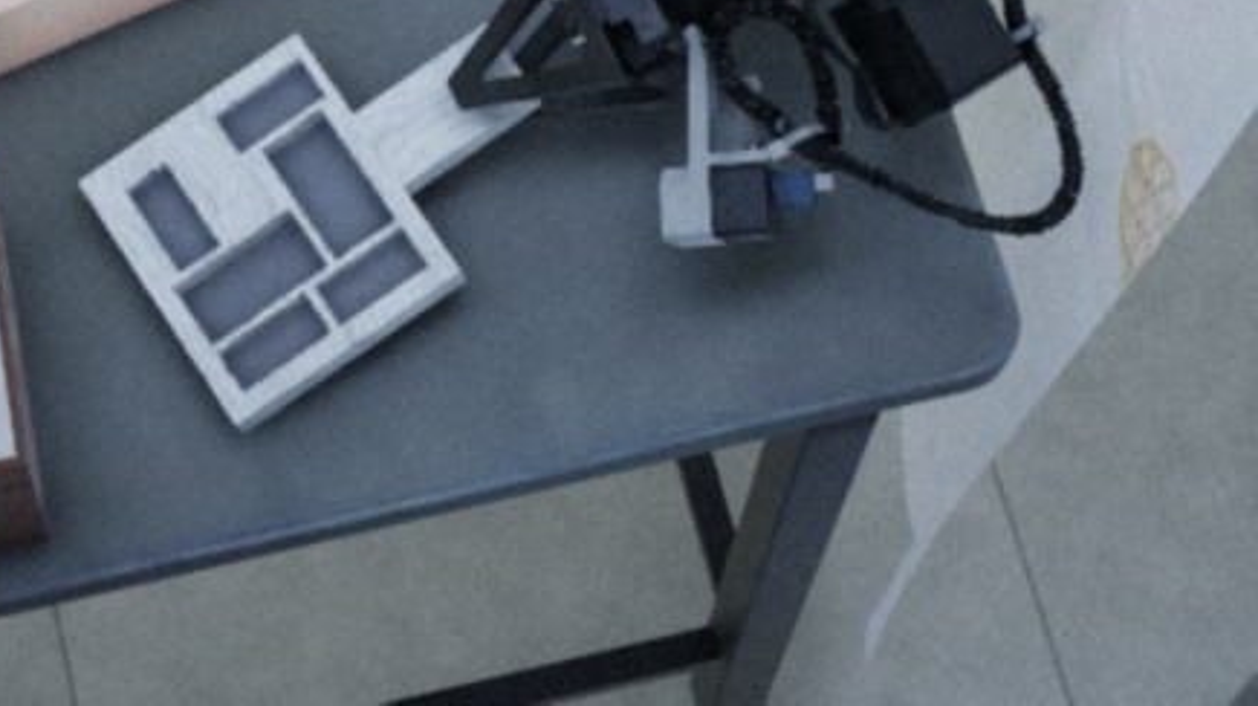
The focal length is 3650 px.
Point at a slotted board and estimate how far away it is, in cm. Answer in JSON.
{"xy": [284, 235], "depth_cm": 158.3}
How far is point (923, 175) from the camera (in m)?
1.609
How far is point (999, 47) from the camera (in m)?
1.492
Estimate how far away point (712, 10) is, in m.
1.522
